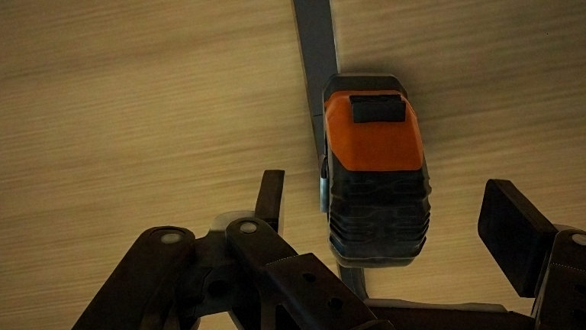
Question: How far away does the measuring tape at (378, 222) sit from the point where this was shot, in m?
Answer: 0.158

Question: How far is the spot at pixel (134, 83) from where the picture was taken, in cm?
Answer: 21.1

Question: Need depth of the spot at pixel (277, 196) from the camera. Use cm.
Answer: 13.9

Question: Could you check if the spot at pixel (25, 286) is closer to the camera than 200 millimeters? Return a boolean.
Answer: false

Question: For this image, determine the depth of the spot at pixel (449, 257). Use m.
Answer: 0.244

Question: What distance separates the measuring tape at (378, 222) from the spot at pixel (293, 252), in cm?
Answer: 5.9

